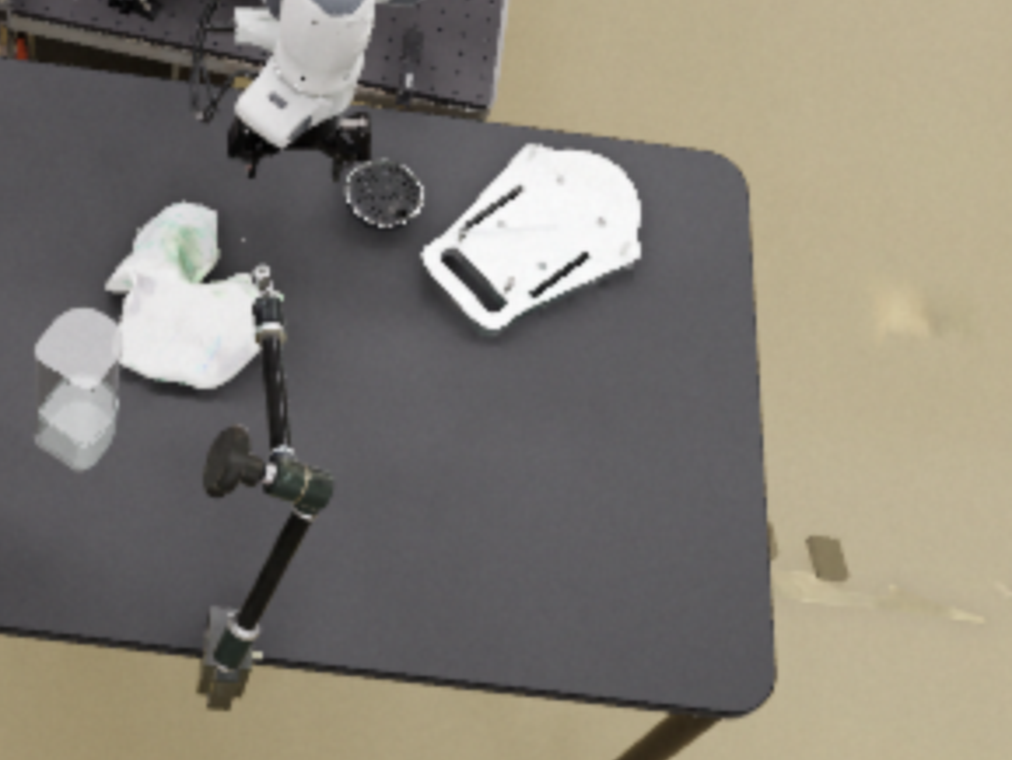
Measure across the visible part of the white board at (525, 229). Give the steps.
True size ≈ 16.1 cm
Opposite edges: (487, 191), (584, 288)
Apparent size = √((584 − 487)² + (288 − 191)²) = 137 px
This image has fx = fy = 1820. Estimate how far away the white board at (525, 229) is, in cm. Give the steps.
Distance from the camera = focal length × true size ÷ apparent size = 1820 × 16.1 ÷ 137 = 213.9 cm
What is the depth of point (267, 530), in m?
1.930
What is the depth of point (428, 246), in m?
2.099
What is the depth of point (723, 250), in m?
2.168
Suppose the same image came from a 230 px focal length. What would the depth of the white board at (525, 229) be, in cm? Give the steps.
Distance from the camera = focal length × true size ÷ apparent size = 230 × 16.1 ÷ 137 = 27.0 cm
